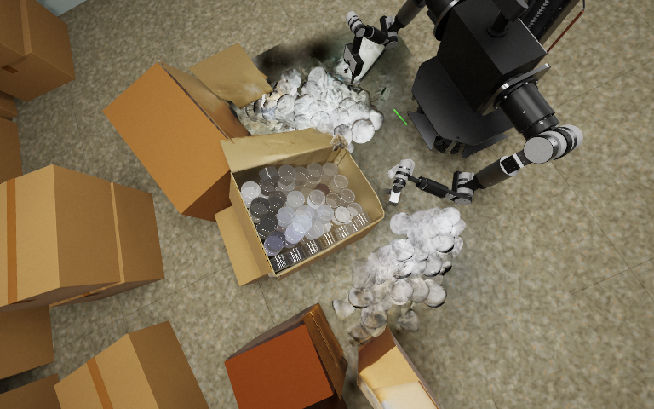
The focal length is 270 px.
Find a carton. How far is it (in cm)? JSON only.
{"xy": [310, 360], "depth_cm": 116.6}
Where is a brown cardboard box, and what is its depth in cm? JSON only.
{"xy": [385, 383], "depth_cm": 113.6}
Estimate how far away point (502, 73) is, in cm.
91.9
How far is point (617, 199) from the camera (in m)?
1.43
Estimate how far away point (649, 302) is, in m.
1.32
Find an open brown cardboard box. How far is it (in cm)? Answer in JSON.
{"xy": [356, 180], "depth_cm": 151.1}
